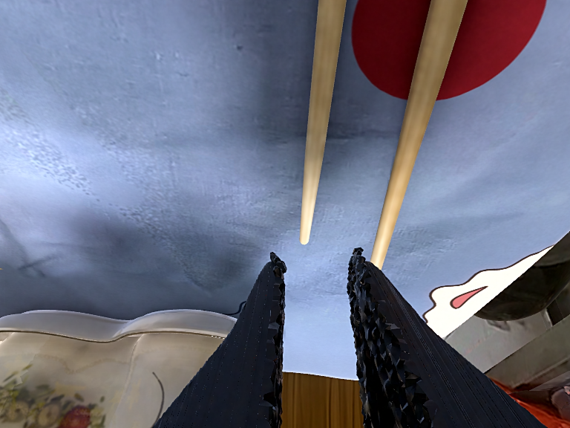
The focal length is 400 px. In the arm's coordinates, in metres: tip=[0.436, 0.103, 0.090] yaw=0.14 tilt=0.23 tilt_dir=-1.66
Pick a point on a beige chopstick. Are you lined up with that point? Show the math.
Beige chopstick: at (329, 35)
Where the gripper would land: (318, 178)
Gap right in the picture ≈ 0.000 m
Gap up in the picture ≈ 0.050 m
Picture right, in the arm's axes = (cos(yaw), sin(yaw)) = (cos(0.14), sin(0.14)) = (0.990, 0.140)
Picture up, in the arm's axes = (-sin(yaw), cos(yaw)) = (-0.140, 0.990)
Move = gap right × picture right + gap up × picture up = 0.000 × (0.990, 0.140) + 0.050 × (-0.140, 0.990) = (-0.007, 0.050) m
Target = tip + move = (0.436, 0.103) + (-0.007, 0.050) = (0.429, 0.153) m
Distance to move = √((-0.007)² + 0.050²) = 0.050 m
Lined up (within 0.02 m)? 0.050 ≥ 0.02, so no
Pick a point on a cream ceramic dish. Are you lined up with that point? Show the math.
Cream ceramic dish: at (194, 321)
Where the gripper would land: (318, 178)
Gap right in the picture ≈ -0.058 m
Gap up in the picture ≈ -0.107 m
Picture right, in the arm's axes = (cos(yaw), sin(yaw)) = (cos(0.14), sin(0.14)) = (0.990, 0.140)
Picture up, in the arm's axes = (-sin(yaw), cos(yaw)) = (-0.140, 0.990)
Move = gap right × picture right + gap up × picture up = -0.058 × (0.990, 0.140) + (-0.107) × (-0.140, 0.990) = (-0.042, -0.114) m
Target = tip + move = (0.436, 0.103) + (-0.042, -0.114) = (0.394, -0.011) m
Distance to move = √((-0.042)² + (-0.114)²) = 0.121 m
Lined up (within 0.02 m)? 0.121 ≥ 0.02, so no
